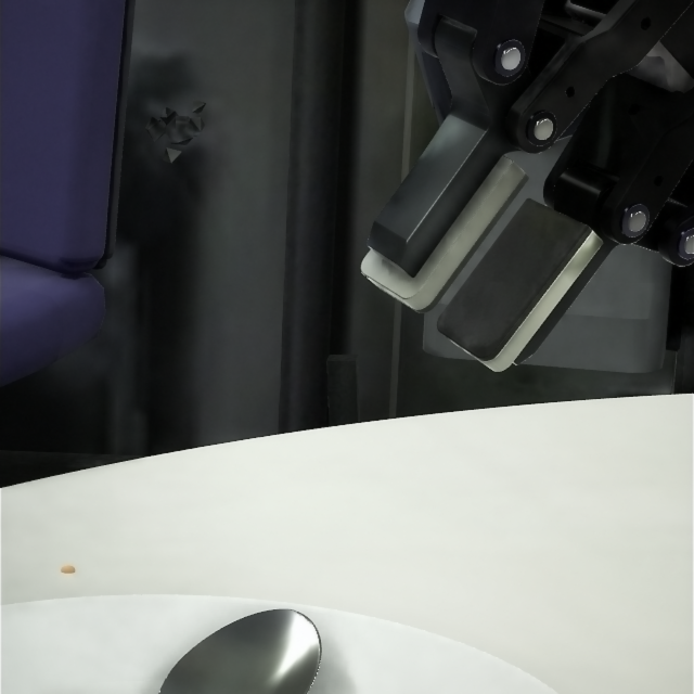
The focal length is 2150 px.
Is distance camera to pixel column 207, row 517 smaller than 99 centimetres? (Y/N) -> Y
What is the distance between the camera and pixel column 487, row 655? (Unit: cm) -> 50.6
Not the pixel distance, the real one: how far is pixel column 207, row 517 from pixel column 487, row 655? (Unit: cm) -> 17.9
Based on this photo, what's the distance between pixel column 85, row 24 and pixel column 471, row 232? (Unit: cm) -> 124.5
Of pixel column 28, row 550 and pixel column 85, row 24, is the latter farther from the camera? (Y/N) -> Y
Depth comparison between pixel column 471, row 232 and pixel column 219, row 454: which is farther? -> pixel column 219, row 454
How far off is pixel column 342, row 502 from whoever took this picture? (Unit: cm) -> 68.8
